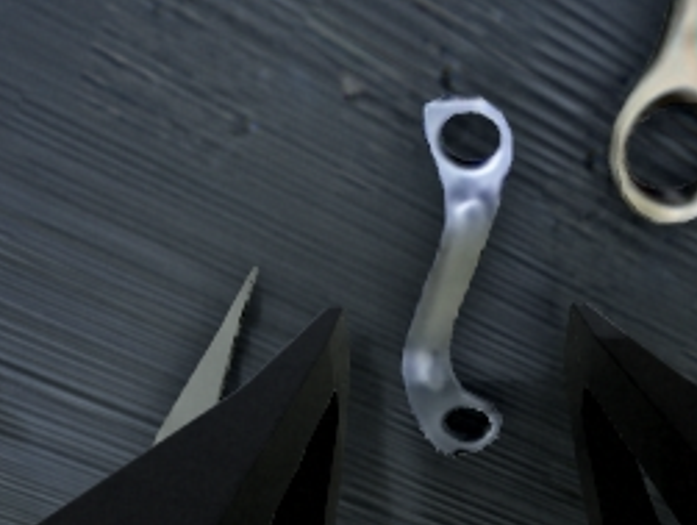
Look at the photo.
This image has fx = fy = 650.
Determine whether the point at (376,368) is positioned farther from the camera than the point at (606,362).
Yes
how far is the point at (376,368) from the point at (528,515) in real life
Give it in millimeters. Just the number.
54
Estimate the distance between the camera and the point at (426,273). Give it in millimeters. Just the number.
129
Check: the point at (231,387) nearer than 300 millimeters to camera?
Yes
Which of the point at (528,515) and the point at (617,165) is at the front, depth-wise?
point at (617,165)
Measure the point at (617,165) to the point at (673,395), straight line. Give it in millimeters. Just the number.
52
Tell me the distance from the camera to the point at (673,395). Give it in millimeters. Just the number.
71
